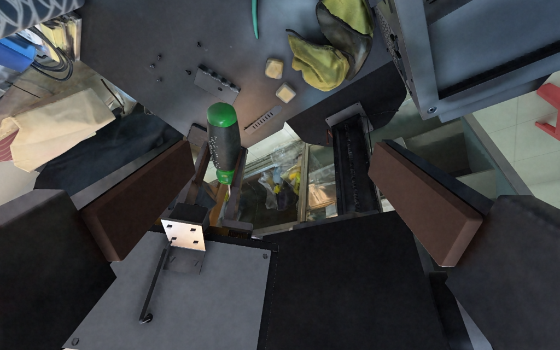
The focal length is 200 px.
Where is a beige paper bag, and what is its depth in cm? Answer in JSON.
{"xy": [53, 130], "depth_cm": 46.6}
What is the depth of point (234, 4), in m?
0.327
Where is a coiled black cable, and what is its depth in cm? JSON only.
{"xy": [64, 59], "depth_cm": 38.5}
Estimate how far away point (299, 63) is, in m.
0.360
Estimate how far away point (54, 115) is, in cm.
45.2
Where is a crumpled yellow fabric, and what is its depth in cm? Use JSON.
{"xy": [328, 61], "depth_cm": 33.0}
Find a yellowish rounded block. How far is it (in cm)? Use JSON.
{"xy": [272, 66], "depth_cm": 38.4}
